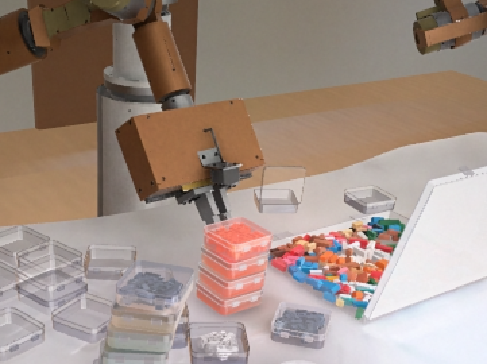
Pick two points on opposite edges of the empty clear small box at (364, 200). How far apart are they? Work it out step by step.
Physical span ~ 6.7 cm
Opposite edges: (345, 203), (393, 196)
Span in pixels = sqrt((393 - 345)**2 + (203 - 196)**2) = 49 px
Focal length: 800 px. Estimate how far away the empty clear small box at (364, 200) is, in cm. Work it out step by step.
Depth = focal length * physical span / span in pixels = 800 * 6.7 / 49 = 109.4 cm
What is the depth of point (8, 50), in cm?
89.6
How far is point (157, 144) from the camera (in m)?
0.850
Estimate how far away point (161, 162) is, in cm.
84.9
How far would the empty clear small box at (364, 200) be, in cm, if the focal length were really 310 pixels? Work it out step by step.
Depth = focal length * physical span / span in pixels = 310 * 6.7 / 49 = 42.4 cm
